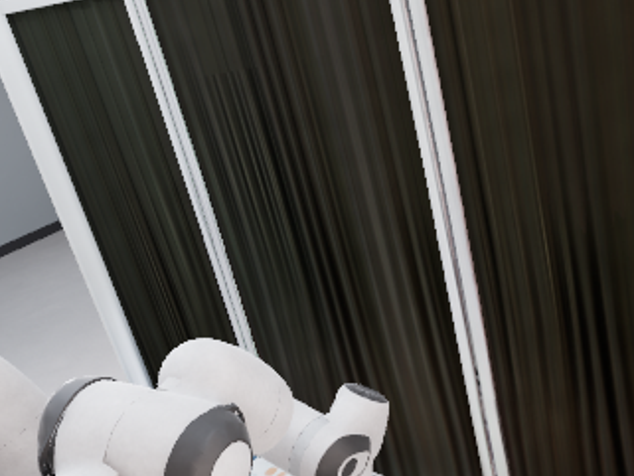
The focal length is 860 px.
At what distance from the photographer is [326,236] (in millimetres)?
1702

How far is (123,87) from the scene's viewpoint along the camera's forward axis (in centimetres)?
181.1

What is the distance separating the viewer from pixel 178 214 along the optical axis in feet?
6.120

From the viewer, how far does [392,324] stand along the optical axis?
1724 millimetres

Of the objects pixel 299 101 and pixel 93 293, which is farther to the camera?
pixel 93 293

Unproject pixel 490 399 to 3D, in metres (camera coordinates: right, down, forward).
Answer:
(0.348, 0.322, 1.675)

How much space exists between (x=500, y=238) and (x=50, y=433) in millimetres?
914

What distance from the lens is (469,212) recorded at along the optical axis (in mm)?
1535

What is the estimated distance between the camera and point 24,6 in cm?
195.1

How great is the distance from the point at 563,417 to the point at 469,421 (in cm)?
22.7

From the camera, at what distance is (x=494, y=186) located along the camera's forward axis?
147.8cm

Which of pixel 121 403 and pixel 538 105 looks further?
pixel 538 105

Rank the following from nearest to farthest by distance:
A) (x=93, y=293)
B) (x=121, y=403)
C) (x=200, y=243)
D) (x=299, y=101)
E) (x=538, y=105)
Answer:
(x=121, y=403) → (x=538, y=105) → (x=299, y=101) → (x=200, y=243) → (x=93, y=293)

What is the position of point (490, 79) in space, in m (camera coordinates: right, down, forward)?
(0.281, -0.249, 1.404)

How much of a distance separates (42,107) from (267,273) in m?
0.712

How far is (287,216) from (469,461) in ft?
2.115

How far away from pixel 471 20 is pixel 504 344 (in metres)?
0.591

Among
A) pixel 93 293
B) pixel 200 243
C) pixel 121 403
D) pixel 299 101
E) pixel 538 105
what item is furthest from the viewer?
pixel 93 293

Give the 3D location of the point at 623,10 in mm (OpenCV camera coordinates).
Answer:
(430, -315, 1222)

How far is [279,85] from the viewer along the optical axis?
1.615 meters

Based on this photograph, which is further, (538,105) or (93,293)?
(93,293)

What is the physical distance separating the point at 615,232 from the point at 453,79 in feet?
1.193

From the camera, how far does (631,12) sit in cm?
121.6
